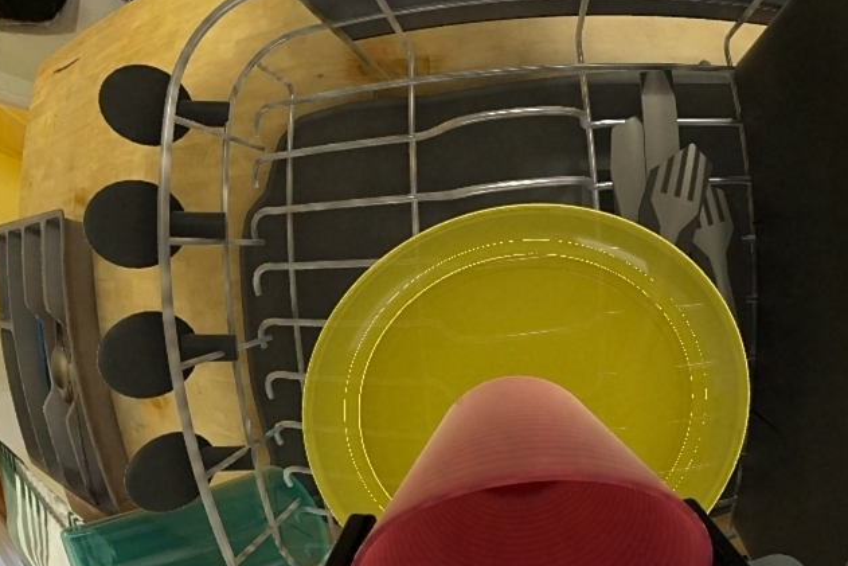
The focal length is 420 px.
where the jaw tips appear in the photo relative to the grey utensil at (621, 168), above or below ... Below.
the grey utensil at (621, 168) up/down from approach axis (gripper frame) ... Up: 11 cm.
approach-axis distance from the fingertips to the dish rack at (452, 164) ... 14 cm.
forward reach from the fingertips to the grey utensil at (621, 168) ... 10 cm.
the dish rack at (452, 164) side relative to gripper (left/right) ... Left.
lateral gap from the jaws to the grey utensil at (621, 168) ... Right: 5 cm.
